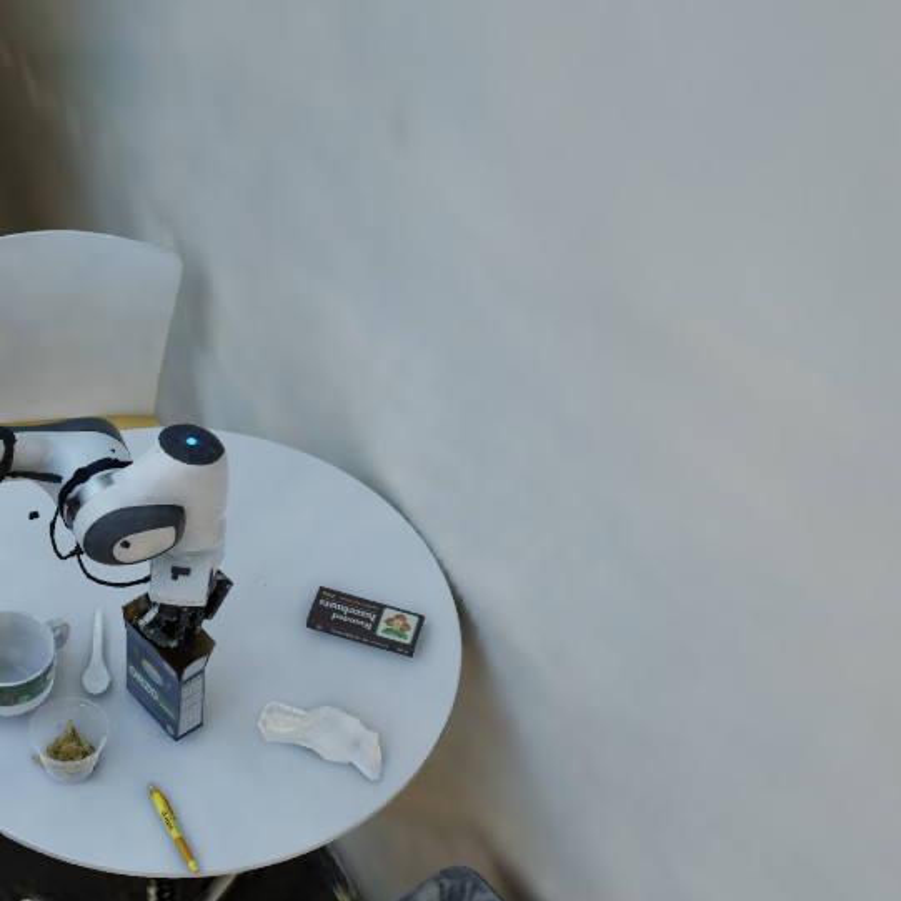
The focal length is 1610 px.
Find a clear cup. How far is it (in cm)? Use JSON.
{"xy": [54, 723], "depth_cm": 199.7}
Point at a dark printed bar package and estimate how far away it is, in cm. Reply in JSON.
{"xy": [375, 622], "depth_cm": 223.0}
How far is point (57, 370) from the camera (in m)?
2.77
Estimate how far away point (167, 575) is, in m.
1.79
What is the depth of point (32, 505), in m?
2.27
